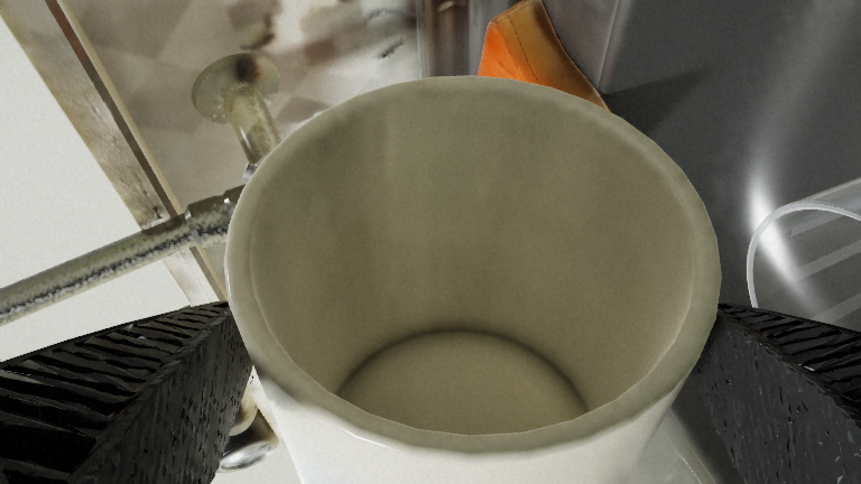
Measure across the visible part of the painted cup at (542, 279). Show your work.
Real size ≈ 7.4 cm
Edges: (225, 279), (720, 279)
Size in the image = 720 − 225 = 495 px
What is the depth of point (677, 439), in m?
0.446
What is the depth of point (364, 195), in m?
0.160
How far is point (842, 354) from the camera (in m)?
0.109
